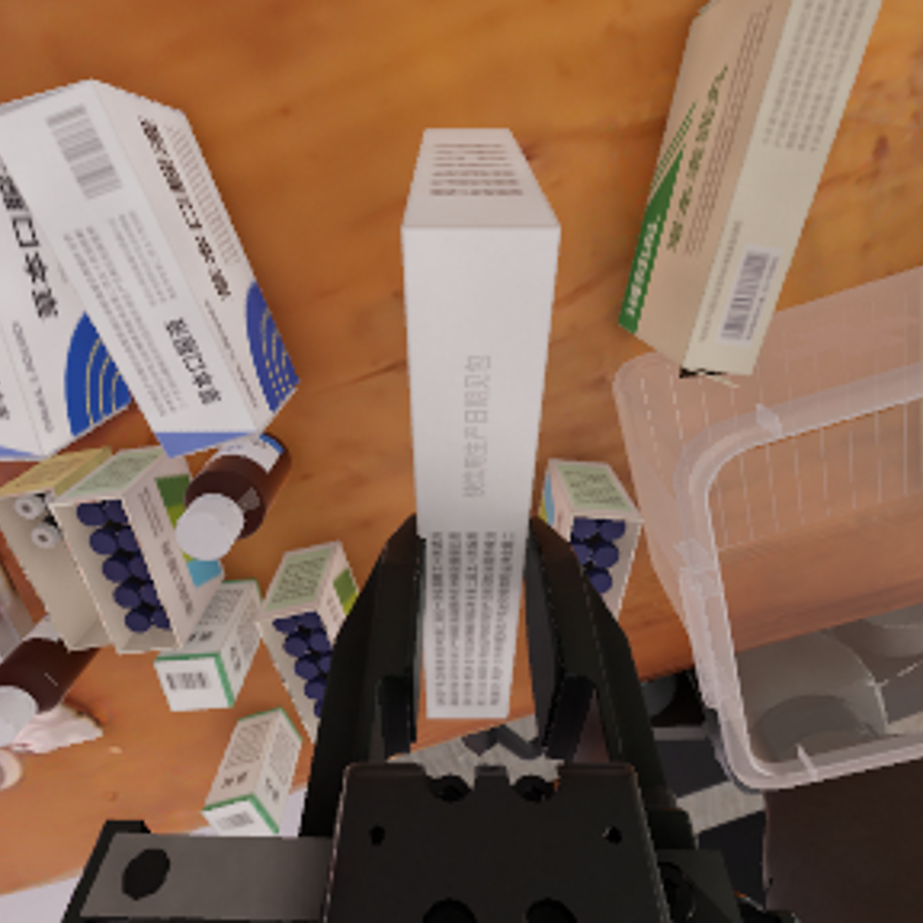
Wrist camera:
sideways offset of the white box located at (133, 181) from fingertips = Left by 13.1 centimetres.
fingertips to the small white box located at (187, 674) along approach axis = 8.3 centimetres.
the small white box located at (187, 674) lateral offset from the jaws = Left by 16.1 centimetres.
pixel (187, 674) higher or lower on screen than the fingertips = Lower.
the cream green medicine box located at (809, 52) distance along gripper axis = 14.0 centimetres.
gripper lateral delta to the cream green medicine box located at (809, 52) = Right by 12.1 centimetres.
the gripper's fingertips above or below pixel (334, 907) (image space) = Above.
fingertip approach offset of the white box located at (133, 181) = 14.1 centimetres.
